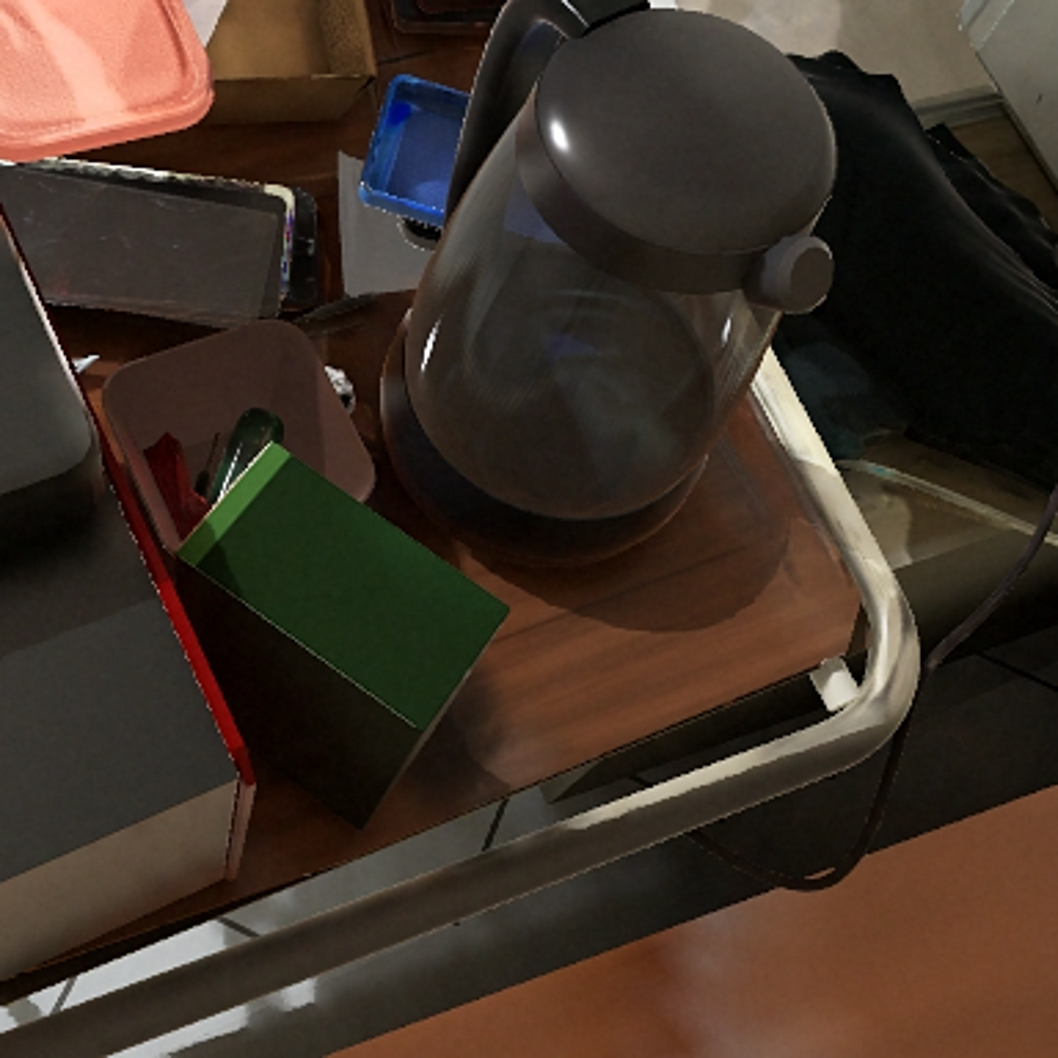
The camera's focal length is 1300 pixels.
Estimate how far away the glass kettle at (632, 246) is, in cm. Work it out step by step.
Physical size ≈ 23.5 cm
Edges: (533, 559), (706, 14)
Size in the image = √((706 - 533)² + (559 - 14)²) = 572 px
Distance = focal length · physical size / size in the image = 1300 · 23.5 / 572 = 53.4 cm
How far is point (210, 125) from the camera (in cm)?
69.9
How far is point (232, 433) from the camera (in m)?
0.600
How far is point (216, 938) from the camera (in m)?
1.232
